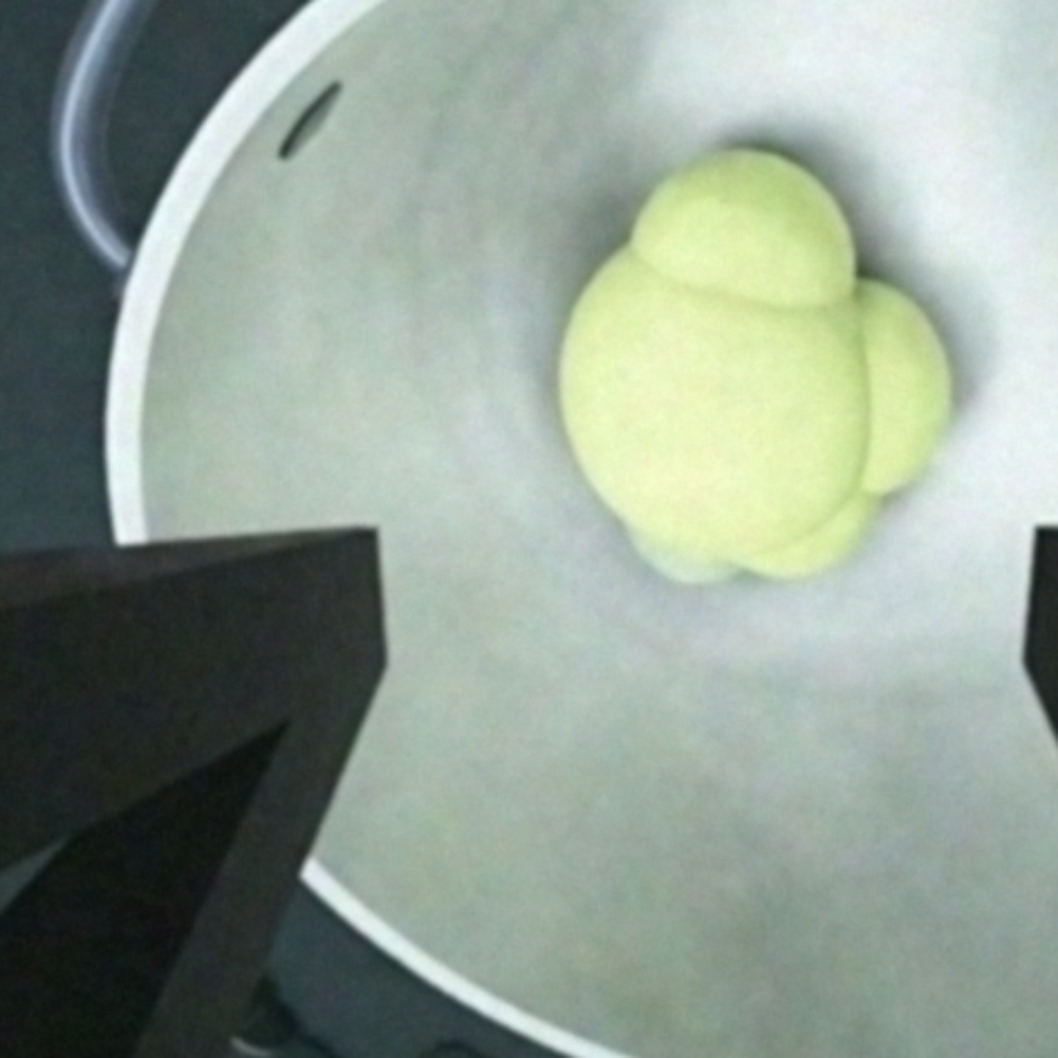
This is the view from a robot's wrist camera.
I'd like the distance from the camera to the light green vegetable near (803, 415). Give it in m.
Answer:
0.144
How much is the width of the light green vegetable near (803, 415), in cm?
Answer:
3.5
